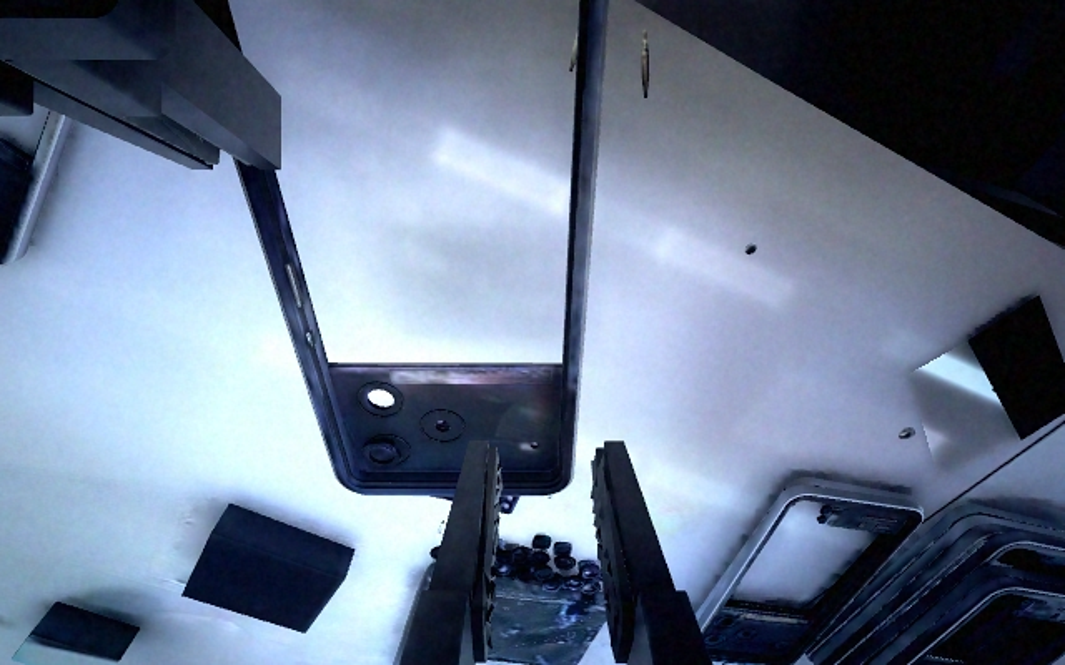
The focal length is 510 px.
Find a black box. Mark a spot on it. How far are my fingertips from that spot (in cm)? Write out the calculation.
Where the fingertips would meet: pixel (546, 470), depth ≈ 11.7 cm
Black box: pixel (257, 564), depth ≈ 29.6 cm
Ahead = object depth − fingertip depth = 29.6 − 11.7 = 17.9 cm
Right of the fingertips ≈ -16.3 cm
Down from the fingertips ≈ 10.3 cm
Total distance = √(ahead² + right² + down²) = √(17.9² + (-16.3)² + 10.3²) = 26.3 cm
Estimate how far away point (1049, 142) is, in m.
0.505
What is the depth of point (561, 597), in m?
0.336
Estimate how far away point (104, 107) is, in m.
0.068
